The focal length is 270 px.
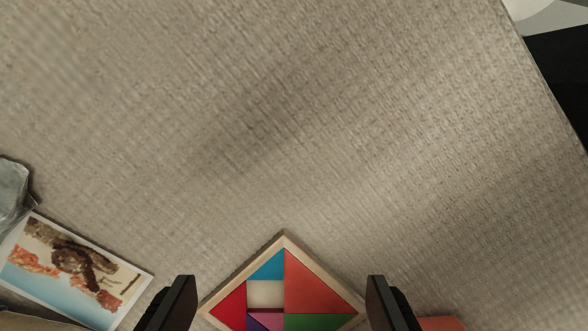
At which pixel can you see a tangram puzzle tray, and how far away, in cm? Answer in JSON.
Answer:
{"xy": [266, 291], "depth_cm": 25.9}

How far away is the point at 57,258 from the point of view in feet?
0.809

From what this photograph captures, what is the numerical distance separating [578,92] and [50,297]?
0.632 meters

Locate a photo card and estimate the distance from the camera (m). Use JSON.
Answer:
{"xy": [64, 266], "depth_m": 0.249}

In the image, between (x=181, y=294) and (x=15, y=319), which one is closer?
(x=181, y=294)

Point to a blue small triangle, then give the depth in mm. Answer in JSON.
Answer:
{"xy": [277, 272], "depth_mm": 246}

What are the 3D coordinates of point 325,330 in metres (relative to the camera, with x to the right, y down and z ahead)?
(0.032, 0.164, 0.265)

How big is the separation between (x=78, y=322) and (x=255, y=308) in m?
0.178

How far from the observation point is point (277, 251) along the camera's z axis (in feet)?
0.783

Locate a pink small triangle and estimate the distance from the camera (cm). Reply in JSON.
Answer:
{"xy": [275, 322], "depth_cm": 26.2}

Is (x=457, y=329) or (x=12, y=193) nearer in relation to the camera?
(x=12, y=193)

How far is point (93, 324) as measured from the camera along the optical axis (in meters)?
0.269

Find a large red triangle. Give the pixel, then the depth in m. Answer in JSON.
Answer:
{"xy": [315, 293], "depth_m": 0.252}

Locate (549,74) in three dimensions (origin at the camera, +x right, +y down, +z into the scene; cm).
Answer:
(35.6, -12.6, 37.2)

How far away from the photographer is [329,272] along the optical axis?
0.250 metres

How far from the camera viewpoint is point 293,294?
0.252m

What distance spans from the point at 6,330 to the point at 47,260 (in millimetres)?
66

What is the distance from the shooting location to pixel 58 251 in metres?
0.244

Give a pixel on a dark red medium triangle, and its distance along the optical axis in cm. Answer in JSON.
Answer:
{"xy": [235, 303], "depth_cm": 25.5}

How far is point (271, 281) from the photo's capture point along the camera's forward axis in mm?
255

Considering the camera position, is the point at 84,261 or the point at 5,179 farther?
the point at 84,261

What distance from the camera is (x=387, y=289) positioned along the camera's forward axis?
11.9 centimetres

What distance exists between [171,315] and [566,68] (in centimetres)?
52.3
